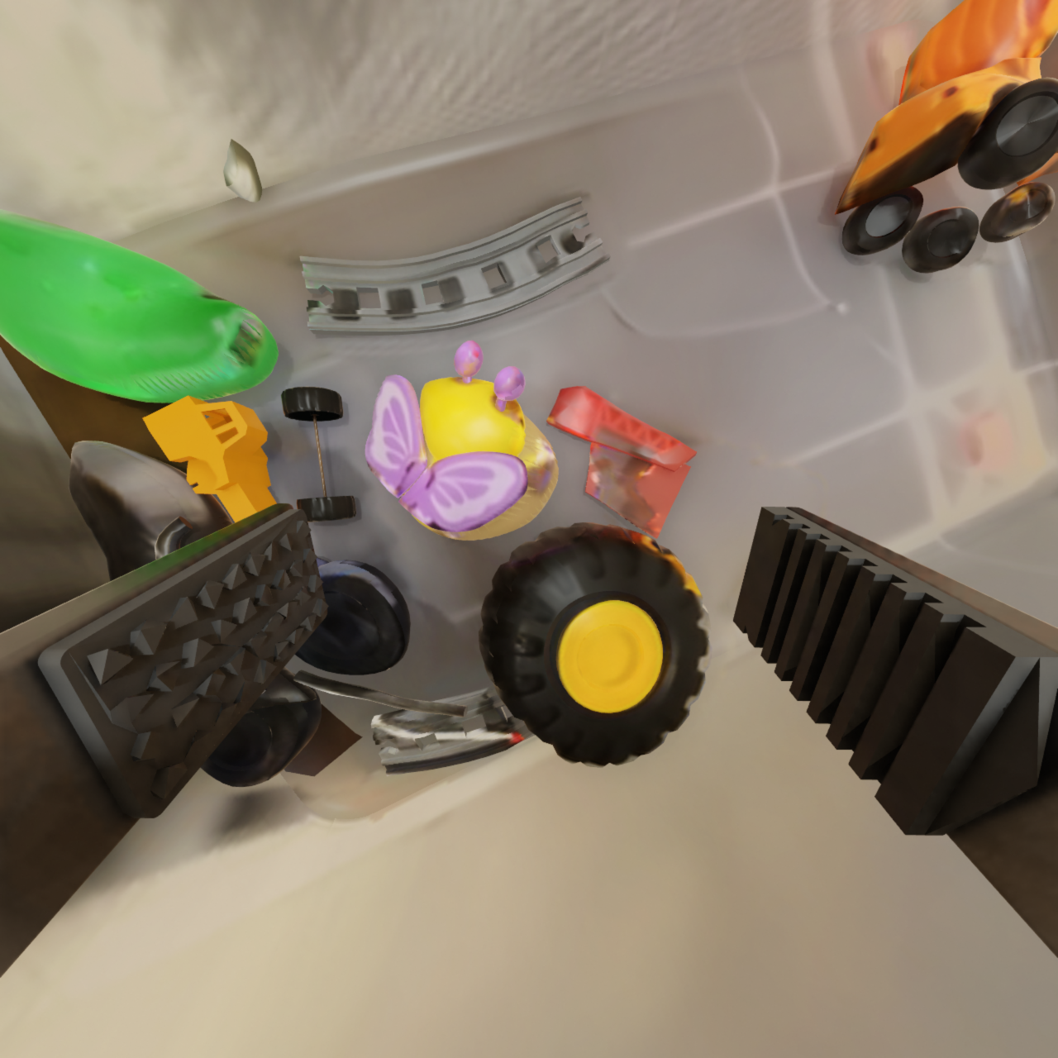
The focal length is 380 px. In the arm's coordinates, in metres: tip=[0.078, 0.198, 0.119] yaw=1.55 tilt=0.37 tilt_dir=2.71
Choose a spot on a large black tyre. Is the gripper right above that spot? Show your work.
Large black tyre: at (637, 653)
Where the gripper would land: (501, 533)
Gap right in the picture: about 0.045 m
Gap up in the picture: about -0.039 m
Picture right, in the arm's axes = (cos(yaw), sin(yaw)) = (cos(1.55), sin(1.55)) = (0.021, 1.000)
Picture up, in the arm's axes = (-sin(yaw), cos(yaw)) = (-1.000, 0.021)
Move = gap right * picture right + gap up * picture up = 0.045 * (0.021, 1.000) + (-0.039) * (-1.000, 0.021) = (0.040, 0.044) m
Target = tip + move = (0.078, 0.198) + (0.040, 0.044) = (0.118, 0.242) m
Length of the move = sqrt(0.040^2 + 0.044^2) = 0.059 m
Lined up (within 0.02 m)? 0.059 >= 0.02, so no
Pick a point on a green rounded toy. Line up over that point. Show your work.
Green rounded toy: at (193, 338)
Where the gripper would land: (501, 533)
Gap right in the picture: about -0.093 m
Gap up in the picture: about 0.061 m
Picture right, in the arm's axes = (cos(yaw), sin(yaw)) = (cos(1.55), sin(1.55)) = (0.021, 1.000)
Picture up, in the arm's axes = (-sin(yaw), cos(yaw)) = (-1.000, 0.021)
Move = gap right * picture right + gap up * picture up = -0.093 * (0.021, 1.000) + 0.061 * (-1.000, 0.021) = (-0.063, -0.092) m
Target = tip + move = (0.078, 0.198) + (-0.063, -0.092) = (0.015, 0.106) m
Length of the move = sqrt((-0.063)^2 + (-0.092)^2) = 0.112 m
Lined up to begin with (within 0.02 m)? 0.112 >= 0.02, so no
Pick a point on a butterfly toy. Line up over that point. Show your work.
Butterfly toy: at (445, 451)
Where the gripper would land: (501, 533)
Gap right in the picture: about -0.020 m
Gap up in the picture: about 0.029 m
Picture right, in the arm's axes = (cos(yaw), sin(yaw)) = (cos(1.55), sin(1.55)) = (0.021, 1.000)
Picture up, in the arm's axes = (-sin(yaw), cos(yaw)) = (-1.000, 0.021)
Move = gap right * picture right + gap up * picture up = -0.020 * (0.021, 1.000) + 0.029 * (-1.000, 0.021) = (-0.029, -0.019) m
Target = tip + move = (0.078, 0.198) + (-0.029, -0.019) = (0.049, 0.179) m
Length of the move = sqrt((-0.029)^2 + (-0.019)^2) = 0.035 m
Lined up to begin with (within 0.02 m)? 0.035 >= 0.02, so no
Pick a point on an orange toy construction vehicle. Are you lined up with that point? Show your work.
Orange toy construction vehicle: at (997, 143)
Where the gripper would land: (501, 533)
Gap right in the picture: about 0.161 m
Gap up in the picture: about 0.131 m
Picture right, in the arm's axes = (cos(yaw), sin(yaw)) = (cos(1.55), sin(1.55)) = (0.021, 1.000)
Picture up, in the arm's axes = (-sin(yaw), cos(yaw)) = (-1.000, 0.021)
Move = gap right * picture right + gap up * picture up = 0.161 * (0.021, 1.000) + 0.131 * (-1.000, 0.021) = (-0.128, 0.164) m
Target = tip + move = (0.078, 0.198) + (-0.128, 0.164) = (-0.050, 0.362) m
Length of the move = sqrt((-0.128)^2 + 0.164^2) = 0.208 m
Lined up (within 0.02 m)? 0.208 >= 0.02, so no
